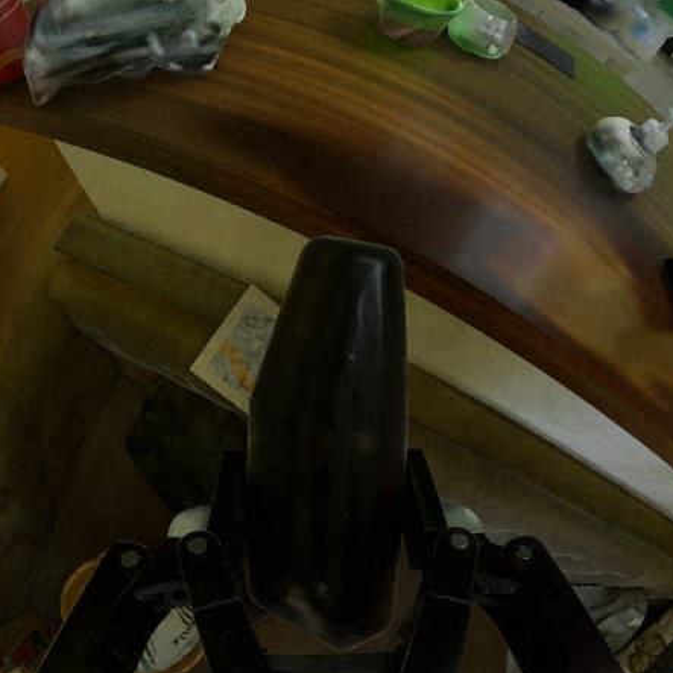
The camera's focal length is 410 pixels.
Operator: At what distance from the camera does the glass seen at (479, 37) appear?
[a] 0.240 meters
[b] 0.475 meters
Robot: a
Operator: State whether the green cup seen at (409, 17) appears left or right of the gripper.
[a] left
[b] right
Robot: b
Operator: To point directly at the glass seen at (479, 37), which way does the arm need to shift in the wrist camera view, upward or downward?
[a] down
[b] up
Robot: b
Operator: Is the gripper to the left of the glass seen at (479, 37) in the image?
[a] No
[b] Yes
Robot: b
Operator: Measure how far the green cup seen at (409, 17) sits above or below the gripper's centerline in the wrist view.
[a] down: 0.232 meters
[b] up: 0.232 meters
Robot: b
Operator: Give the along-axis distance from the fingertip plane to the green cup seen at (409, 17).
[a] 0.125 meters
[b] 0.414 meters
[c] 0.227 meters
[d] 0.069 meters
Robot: c
